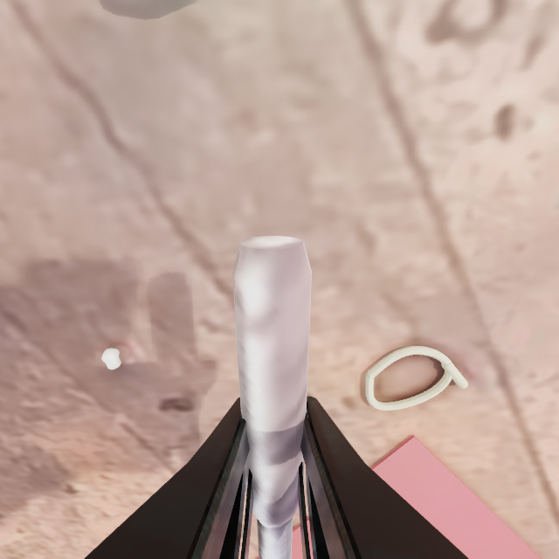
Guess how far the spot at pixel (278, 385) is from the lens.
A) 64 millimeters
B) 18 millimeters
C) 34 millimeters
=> A
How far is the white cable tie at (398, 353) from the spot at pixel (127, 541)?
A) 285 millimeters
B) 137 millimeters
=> B
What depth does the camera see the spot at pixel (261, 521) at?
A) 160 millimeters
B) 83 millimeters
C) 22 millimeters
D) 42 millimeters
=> B
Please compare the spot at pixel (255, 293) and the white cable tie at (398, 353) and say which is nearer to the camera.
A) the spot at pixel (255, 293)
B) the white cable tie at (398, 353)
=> A
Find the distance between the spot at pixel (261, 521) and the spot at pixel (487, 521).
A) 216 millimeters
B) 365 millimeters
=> A
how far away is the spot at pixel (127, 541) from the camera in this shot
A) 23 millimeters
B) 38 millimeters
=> B
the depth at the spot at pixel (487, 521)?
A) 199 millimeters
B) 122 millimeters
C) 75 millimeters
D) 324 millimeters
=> A
